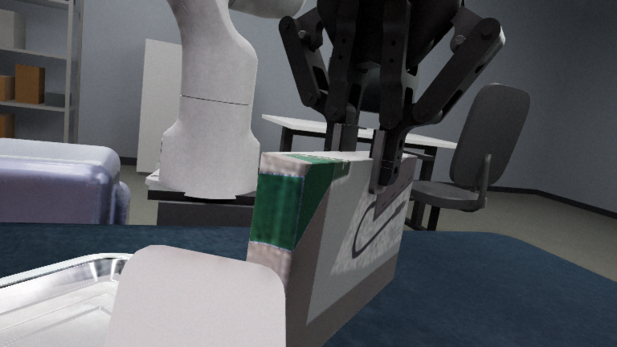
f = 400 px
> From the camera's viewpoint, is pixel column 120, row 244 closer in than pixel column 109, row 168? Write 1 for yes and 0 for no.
1
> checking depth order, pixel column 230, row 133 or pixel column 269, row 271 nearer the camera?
pixel column 269, row 271
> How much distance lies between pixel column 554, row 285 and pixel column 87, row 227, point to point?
~528 mm
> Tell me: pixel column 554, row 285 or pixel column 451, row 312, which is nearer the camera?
pixel column 451, row 312
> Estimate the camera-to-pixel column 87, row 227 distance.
~423 mm
